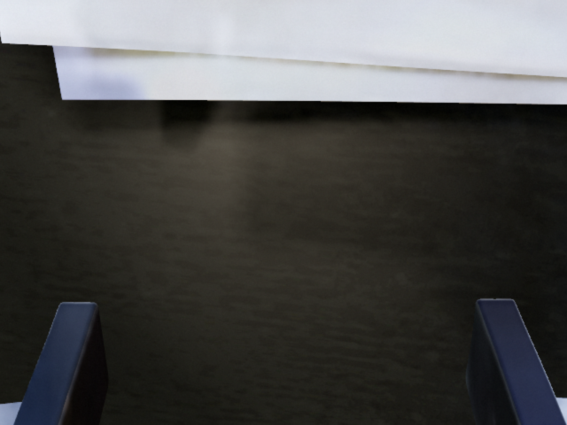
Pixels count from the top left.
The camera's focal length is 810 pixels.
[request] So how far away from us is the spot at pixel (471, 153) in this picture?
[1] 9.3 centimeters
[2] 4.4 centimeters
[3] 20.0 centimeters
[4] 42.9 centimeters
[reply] [3] 20.0 centimeters
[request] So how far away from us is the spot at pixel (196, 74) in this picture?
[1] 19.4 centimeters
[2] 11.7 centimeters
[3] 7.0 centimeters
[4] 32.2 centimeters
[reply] [1] 19.4 centimeters
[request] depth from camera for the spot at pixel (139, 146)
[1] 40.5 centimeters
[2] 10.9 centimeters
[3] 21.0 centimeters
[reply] [3] 21.0 centimeters
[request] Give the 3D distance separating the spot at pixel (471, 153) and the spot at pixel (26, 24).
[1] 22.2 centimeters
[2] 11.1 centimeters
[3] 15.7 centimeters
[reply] [2] 11.1 centimeters
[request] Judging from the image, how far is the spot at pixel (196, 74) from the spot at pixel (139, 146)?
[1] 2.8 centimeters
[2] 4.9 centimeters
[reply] [1] 2.8 centimeters
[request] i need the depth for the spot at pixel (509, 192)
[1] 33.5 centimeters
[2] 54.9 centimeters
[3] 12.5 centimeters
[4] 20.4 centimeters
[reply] [4] 20.4 centimeters
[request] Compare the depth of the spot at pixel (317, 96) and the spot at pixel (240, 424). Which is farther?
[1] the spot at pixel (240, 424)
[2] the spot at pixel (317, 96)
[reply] [1] the spot at pixel (240, 424)
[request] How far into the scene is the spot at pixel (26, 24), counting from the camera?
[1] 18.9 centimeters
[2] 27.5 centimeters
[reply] [1] 18.9 centimeters
